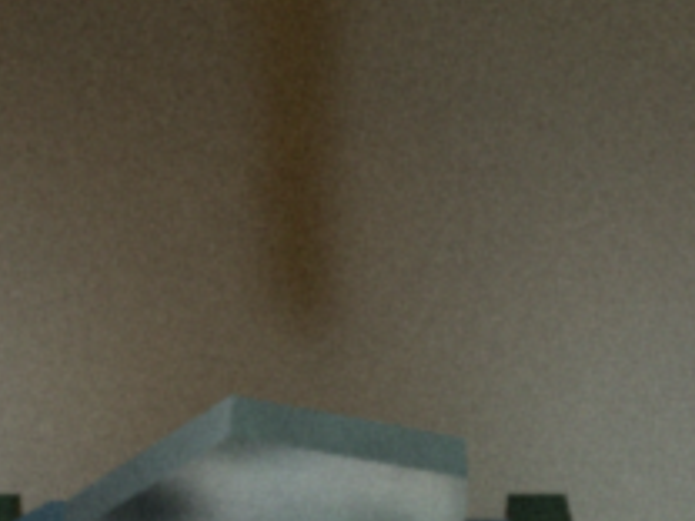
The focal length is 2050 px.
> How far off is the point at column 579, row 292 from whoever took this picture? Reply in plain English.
Roughly 19.7 cm from the viewpoint.
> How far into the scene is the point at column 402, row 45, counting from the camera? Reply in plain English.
It's about 18.1 cm away.
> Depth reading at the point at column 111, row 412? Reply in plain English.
Looks like 20.5 cm.
